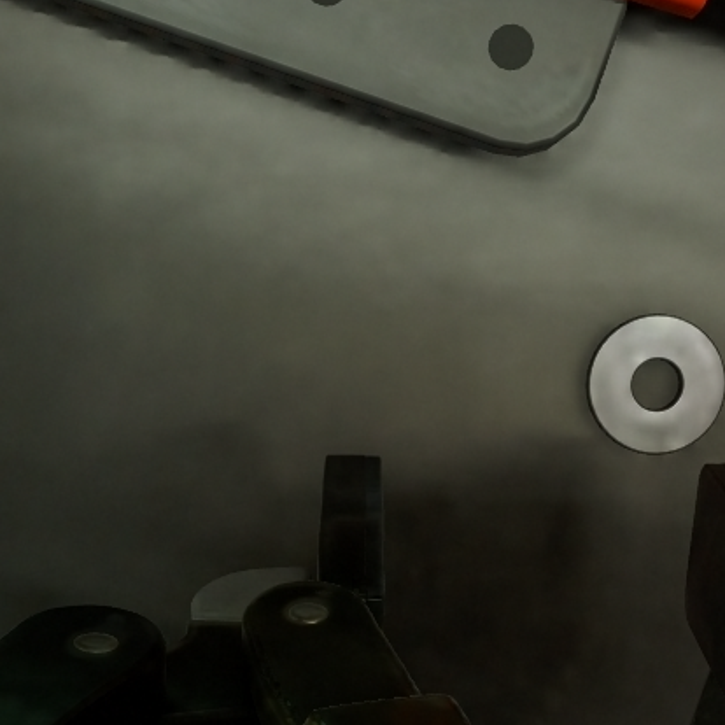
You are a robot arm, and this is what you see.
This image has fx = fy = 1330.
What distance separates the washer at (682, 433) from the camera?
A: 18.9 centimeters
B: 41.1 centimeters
A
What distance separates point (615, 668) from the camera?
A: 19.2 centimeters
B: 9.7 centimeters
A
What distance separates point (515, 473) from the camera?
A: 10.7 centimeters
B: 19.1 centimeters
B
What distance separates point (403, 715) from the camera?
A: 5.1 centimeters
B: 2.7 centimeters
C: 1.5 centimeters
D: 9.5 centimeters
D
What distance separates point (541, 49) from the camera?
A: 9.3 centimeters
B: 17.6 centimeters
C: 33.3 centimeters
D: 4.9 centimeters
B
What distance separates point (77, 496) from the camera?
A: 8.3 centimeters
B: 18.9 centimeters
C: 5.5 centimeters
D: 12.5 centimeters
B
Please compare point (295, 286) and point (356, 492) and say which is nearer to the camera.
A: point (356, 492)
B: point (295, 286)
A
